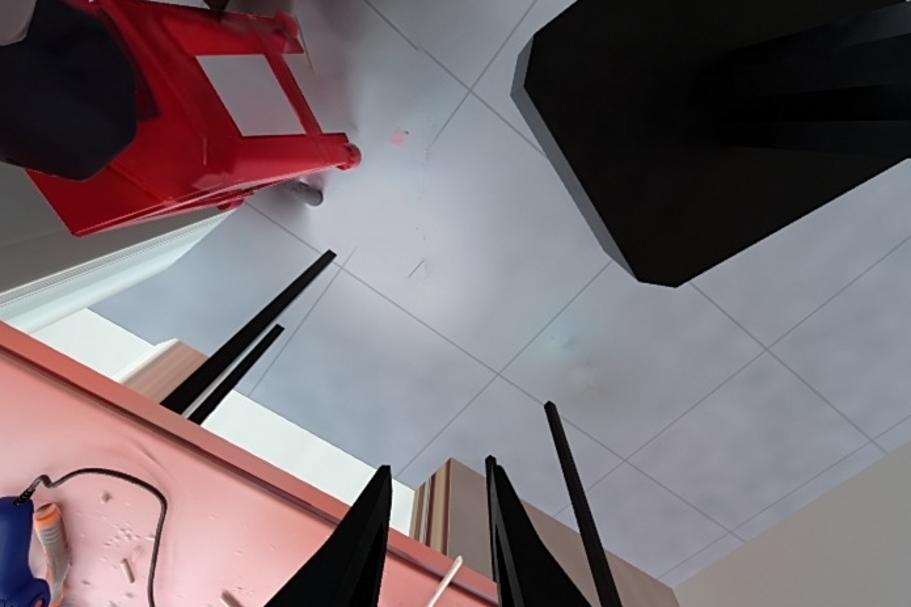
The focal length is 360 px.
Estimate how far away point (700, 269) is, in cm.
79.6
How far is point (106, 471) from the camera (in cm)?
28.7
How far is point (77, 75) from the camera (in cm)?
42.8
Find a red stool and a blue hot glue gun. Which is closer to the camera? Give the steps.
Red stool: pixel (173, 95), depth ≈ 51.3 cm
Blue hot glue gun: pixel (4, 584), depth ≈ 30.1 cm
Comparison: 30.1 < 51.3
Closer to the camera: blue hot glue gun
